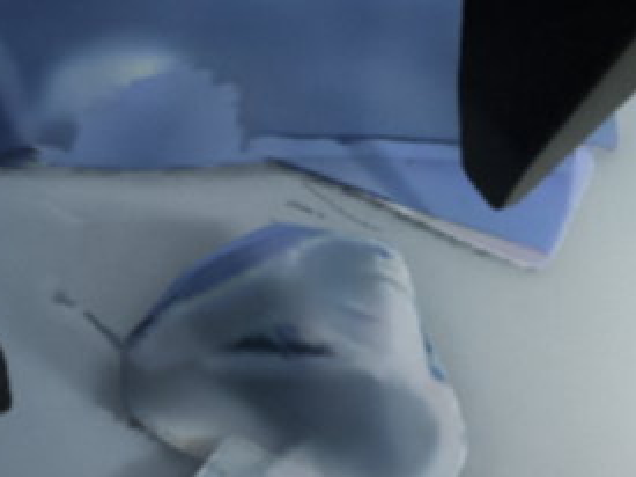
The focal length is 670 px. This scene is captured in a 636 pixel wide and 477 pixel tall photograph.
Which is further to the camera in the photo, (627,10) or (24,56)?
(24,56)

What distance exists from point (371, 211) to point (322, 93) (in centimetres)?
3.8

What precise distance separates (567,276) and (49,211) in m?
0.137

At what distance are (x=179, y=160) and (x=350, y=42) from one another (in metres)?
0.058

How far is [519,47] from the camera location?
7.6cm

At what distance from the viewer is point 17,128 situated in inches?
7.46

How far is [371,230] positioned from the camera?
164 mm

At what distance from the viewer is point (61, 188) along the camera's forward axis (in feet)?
0.596

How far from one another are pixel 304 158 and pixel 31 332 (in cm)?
8.3

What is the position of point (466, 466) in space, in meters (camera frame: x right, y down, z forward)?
(0.029, 0.044, 0.123)

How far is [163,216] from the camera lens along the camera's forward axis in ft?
0.562

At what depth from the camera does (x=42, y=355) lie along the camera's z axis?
145 mm

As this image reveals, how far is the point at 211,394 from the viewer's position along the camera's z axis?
131mm

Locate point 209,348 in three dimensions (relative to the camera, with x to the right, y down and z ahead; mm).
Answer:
(-22, 22, 132)

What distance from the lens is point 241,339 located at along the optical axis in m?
0.129
